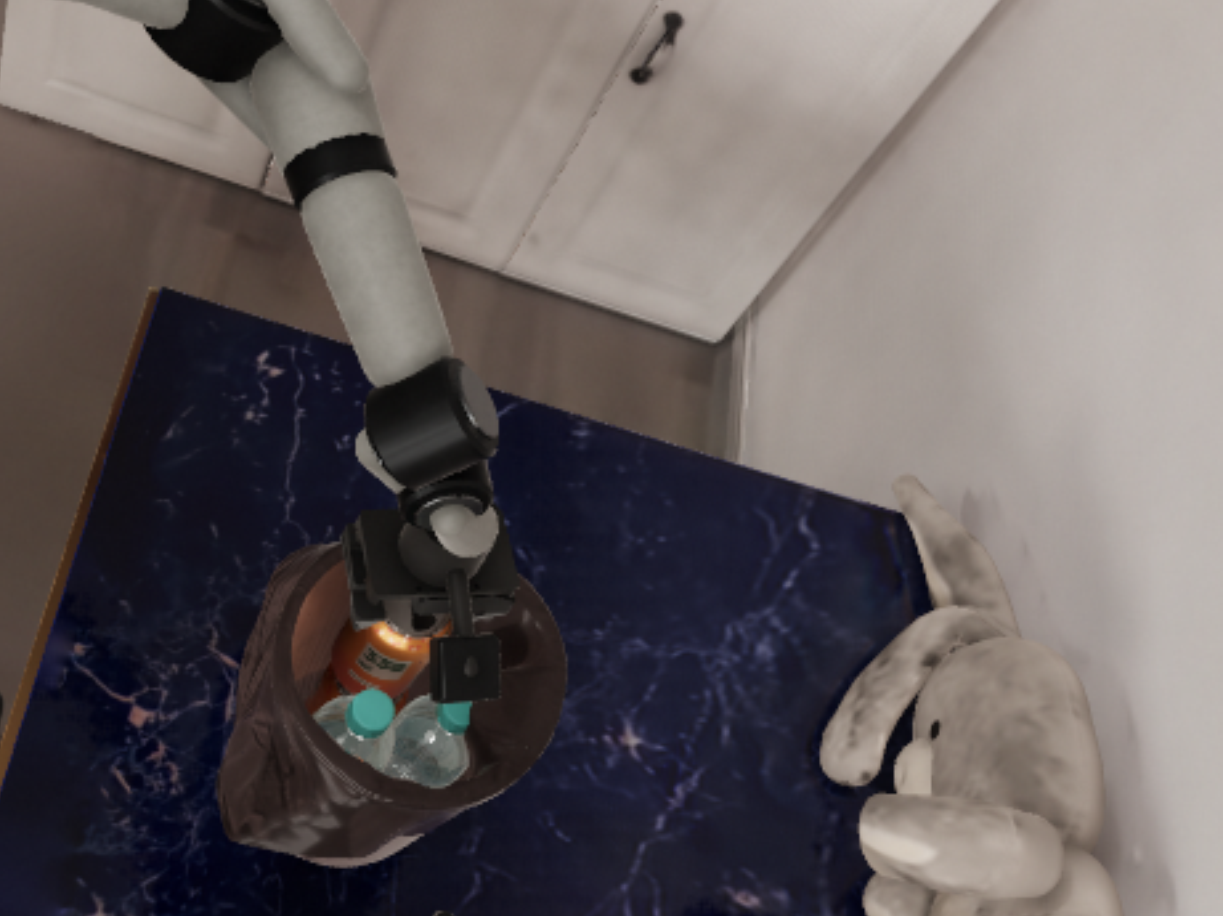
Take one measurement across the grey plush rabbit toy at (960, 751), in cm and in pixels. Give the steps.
True size ≈ 24.1 cm
Opposite edges: (828, 776), (1093, 727)
Apparent size = √((1093 - 828)² + (776 - 727)²) = 269 px
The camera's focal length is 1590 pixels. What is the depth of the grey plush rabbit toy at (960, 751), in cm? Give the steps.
Distance = focal length · true size / apparent size = 1590 · 24.1 / 269 = 142.4 cm
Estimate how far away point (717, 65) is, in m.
2.182
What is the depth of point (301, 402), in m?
1.436
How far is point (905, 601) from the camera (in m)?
1.605
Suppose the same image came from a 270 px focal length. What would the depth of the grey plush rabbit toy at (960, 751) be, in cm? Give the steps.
Distance = focal length · true size / apparent size = 270 · 24.1 / 269 = 24.2 cm
